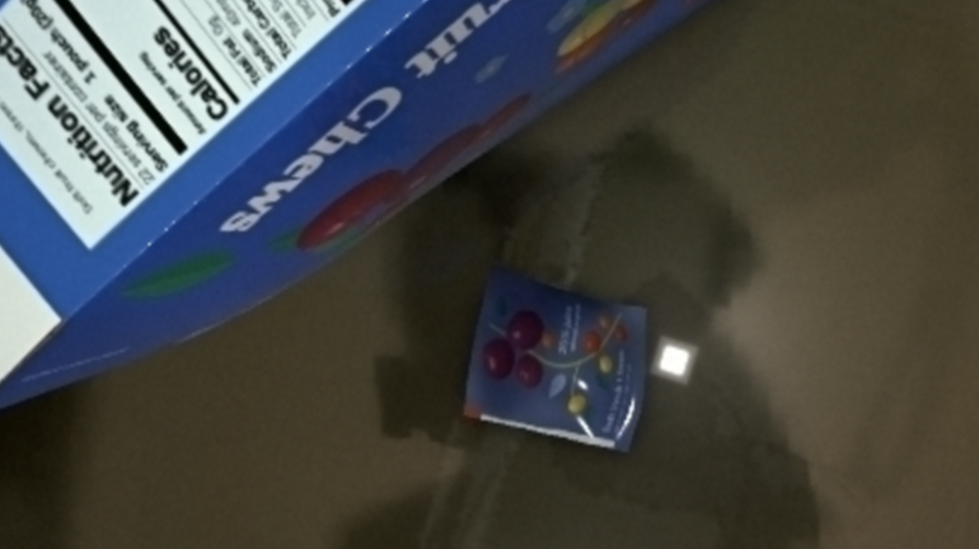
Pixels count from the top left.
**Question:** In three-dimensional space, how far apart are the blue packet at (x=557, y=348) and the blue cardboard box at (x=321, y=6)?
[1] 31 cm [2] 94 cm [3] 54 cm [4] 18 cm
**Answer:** 4

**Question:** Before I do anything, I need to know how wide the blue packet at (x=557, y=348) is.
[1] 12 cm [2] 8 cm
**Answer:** 2

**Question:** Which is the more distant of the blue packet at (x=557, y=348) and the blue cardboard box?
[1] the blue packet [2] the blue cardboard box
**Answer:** 1

